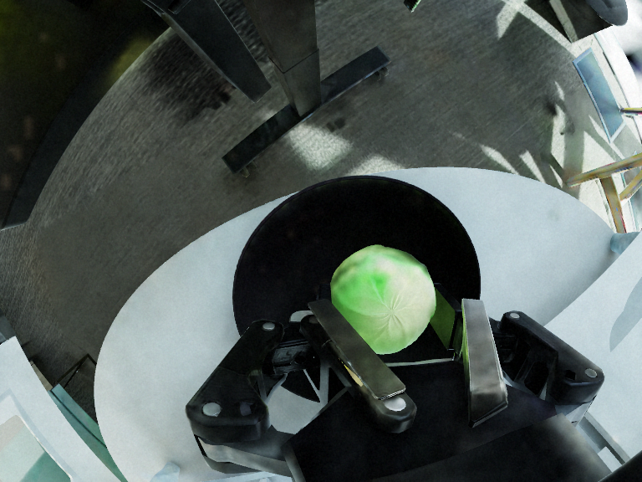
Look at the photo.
1. Please report the distance between the lens and the surface at (634, 171). Roughly is fine.
88 cm
2. Report the depth value at the chair at (634, 161). Roughly is fine.
59 cm
3. Which is further into the scene, the surface at (319, 431) or the surface at (639, 275)?
the surface at (639, 275)
4. how far away is the surface at (619, 282) from the camera in this shot
Roughly is fine.
15 cm
5. I need to know: is the surface at (99, 474) over 14 cm from the camera? (Y/N)
Y
6. Depth of the surface at (531, 330) from the viewer? Roughly is fine.
10 cm
7. Does the surface at (237, 443) sit beyond the 4 cm mark from the camera? (Y/N)
Y
